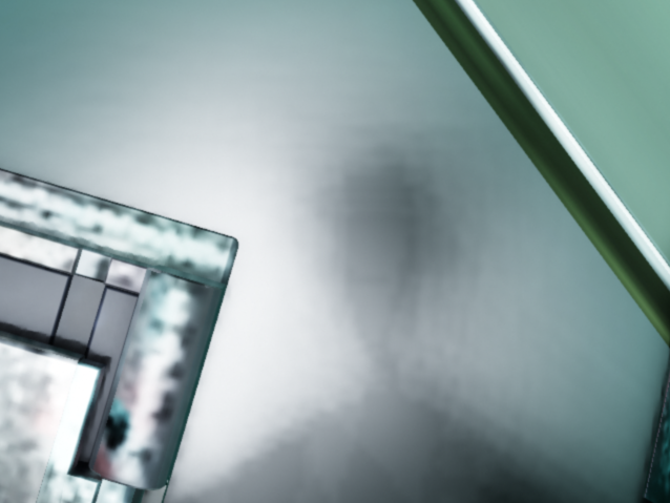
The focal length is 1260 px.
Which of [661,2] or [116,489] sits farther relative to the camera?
[661,2]

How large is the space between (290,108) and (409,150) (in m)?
0.015

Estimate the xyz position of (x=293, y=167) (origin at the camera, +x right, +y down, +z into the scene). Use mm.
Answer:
(-5, -10, 153)

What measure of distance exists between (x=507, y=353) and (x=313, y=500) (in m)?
0.030

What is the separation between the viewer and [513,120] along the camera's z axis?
0.155 m

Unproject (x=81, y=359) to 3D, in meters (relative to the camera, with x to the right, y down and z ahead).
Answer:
(-0.028, 0.012, 0.136)

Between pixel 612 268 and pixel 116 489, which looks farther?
pixel 612 268

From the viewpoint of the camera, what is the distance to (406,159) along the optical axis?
0.505 ft

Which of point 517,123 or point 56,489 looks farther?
point 517,123

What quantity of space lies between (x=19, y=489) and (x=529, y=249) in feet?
0.218

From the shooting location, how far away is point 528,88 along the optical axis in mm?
155

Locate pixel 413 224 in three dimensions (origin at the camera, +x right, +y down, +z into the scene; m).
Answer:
(0.010, -0.003, 0.154)

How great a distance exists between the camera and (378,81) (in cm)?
15.4

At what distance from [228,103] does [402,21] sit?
0.93 inches

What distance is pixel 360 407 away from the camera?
0.154 meters

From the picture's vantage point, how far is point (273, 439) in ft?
0.503

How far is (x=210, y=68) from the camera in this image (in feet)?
0.501

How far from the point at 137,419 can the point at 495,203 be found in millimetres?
51

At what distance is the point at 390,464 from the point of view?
15.4 cm

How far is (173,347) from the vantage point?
0.442ft
